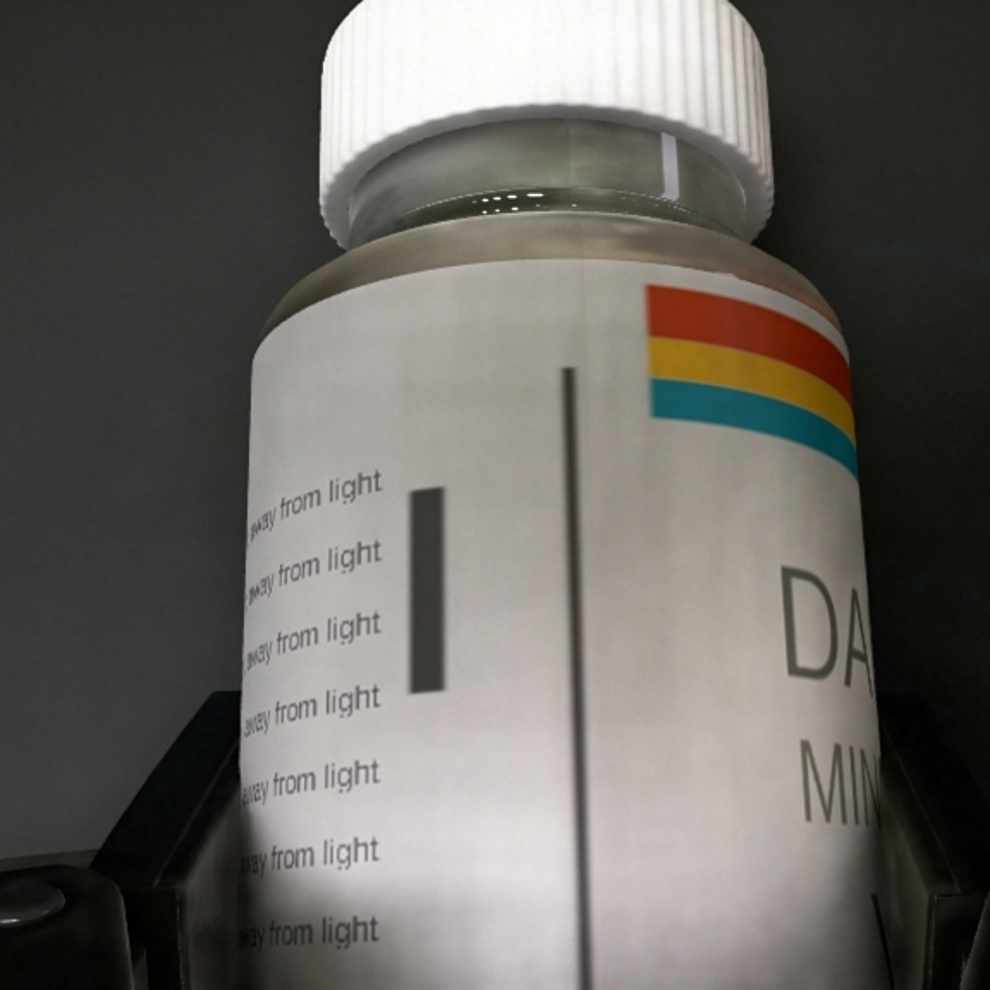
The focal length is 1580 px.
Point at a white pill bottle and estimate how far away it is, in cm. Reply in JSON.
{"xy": [648, 753], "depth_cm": 10.2}
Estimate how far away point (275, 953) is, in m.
0.107
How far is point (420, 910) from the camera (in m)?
0.100
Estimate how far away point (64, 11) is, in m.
0.178
